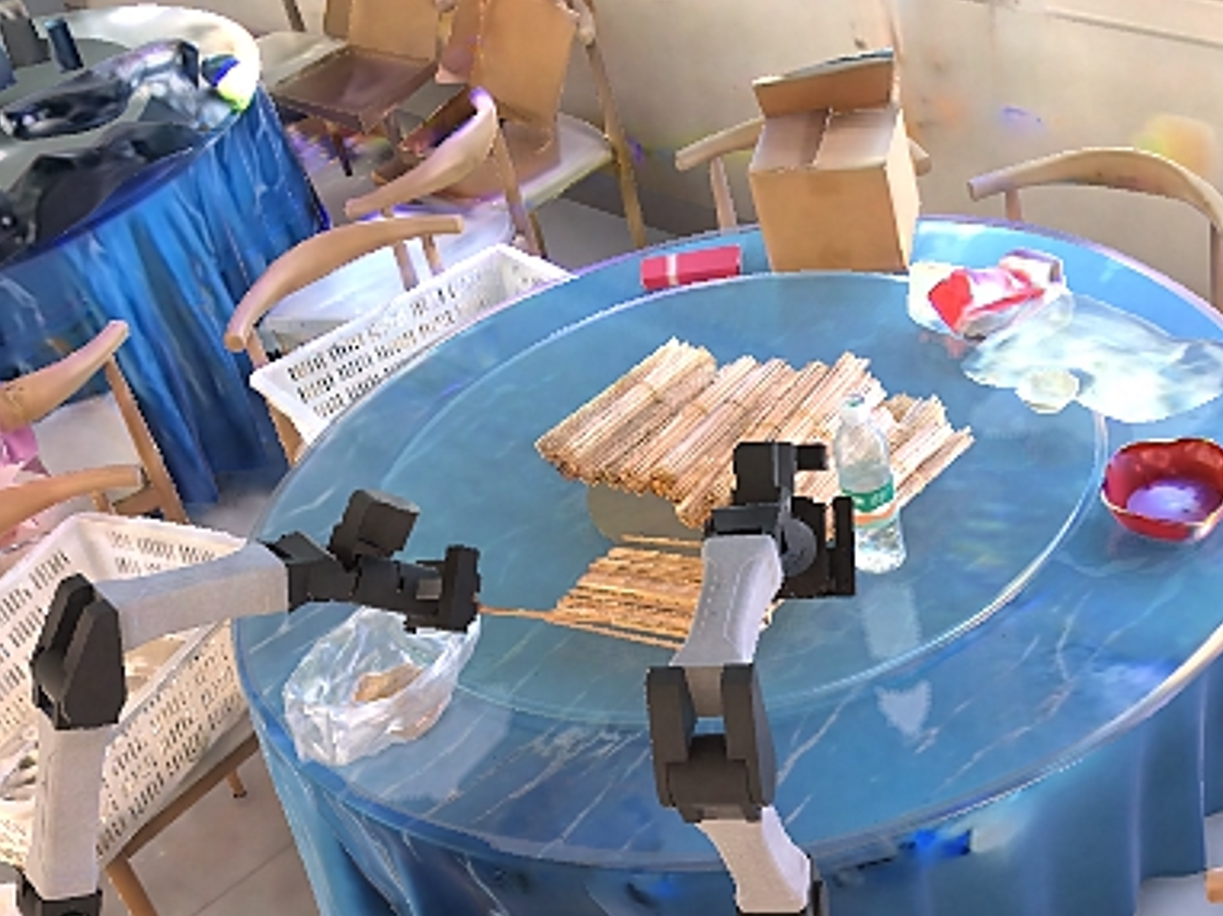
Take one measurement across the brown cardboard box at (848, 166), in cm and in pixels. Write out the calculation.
True size ≈ 25.0 cm
Opposite edges: (749, 184), (909, 156)
Size in the image = √((909 - 749)² + (184 - 156)²) = 162 px
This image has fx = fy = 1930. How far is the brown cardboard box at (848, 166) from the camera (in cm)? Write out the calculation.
Distance = focal length · true size / size in the image = 1930 · 25.0 / 162 = 297.8 cm
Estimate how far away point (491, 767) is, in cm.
222.1
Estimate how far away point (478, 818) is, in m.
2.16
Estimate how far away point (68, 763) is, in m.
1.91
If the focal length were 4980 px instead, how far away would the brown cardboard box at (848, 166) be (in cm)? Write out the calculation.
Distance = focal length · true size / size in the image = 4980 · 25.0 / 162 = 768.5 cm
